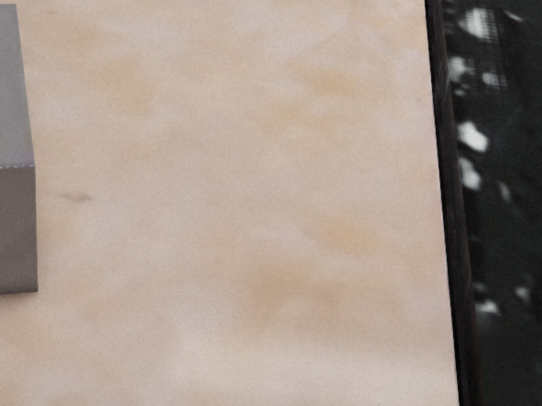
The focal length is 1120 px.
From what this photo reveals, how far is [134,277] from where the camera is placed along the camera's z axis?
23.0 cm

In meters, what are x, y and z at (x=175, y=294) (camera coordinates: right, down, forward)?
(-0.019, 0.019, 0.228)

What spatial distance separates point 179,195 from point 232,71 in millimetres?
57

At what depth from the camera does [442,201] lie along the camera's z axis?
0.956ft

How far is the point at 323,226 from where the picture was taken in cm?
25.0

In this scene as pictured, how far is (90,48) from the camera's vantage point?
0.30 m

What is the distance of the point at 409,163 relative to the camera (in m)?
0.27

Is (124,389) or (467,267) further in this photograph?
(467,267)

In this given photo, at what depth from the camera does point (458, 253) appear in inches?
10.08

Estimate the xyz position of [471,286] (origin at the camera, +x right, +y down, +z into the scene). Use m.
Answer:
(0.042, 0.017, 0.235)

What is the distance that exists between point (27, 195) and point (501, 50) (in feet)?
0.52

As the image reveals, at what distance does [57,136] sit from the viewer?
0.875 feet

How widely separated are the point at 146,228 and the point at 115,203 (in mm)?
11

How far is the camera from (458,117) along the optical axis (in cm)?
28.6

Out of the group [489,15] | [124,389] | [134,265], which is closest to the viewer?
[124,389]

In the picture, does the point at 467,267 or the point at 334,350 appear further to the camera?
the point at 467,267

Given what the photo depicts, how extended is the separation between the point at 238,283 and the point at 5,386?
54 mm

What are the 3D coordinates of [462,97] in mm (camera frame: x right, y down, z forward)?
(50, -28, 294)

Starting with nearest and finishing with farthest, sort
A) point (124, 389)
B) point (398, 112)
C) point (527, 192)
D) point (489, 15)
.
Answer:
point (124, 389)
point (527, 192)
point (398, 112)
point (489, 15)

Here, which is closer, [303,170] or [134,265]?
[134,265]

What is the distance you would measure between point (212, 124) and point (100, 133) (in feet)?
0.09

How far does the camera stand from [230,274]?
23.4cm

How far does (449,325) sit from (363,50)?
109 mm
